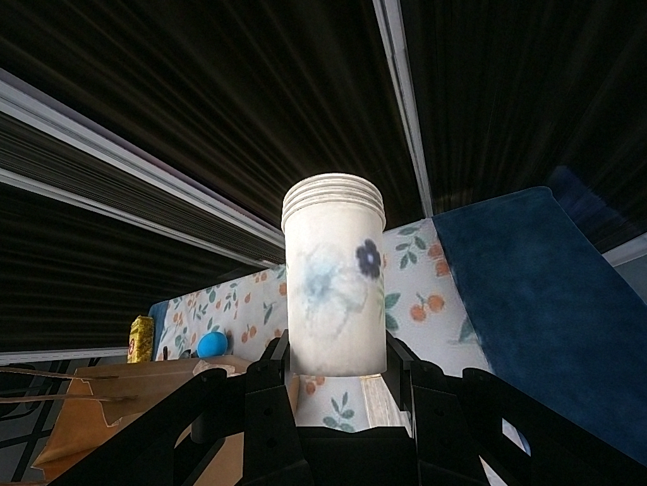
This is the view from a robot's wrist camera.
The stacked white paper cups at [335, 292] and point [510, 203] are 33.4 centimetres apart.
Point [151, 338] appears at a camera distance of 68.9 centimetres.
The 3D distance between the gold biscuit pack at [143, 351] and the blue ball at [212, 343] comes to 40.9 centimetres.
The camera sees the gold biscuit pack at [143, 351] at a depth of 64.6 centimetres.
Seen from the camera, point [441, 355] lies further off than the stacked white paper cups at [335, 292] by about 17.3 centimetres.
